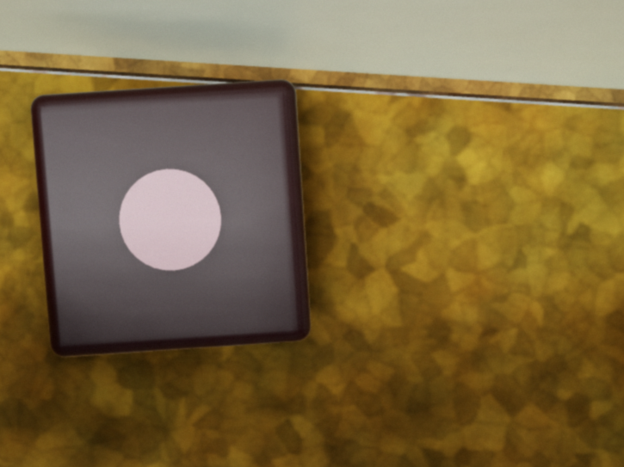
the dark block near (129, 267) breadth: 35 mm
depth to the dark block near (129, 267): 104 mm
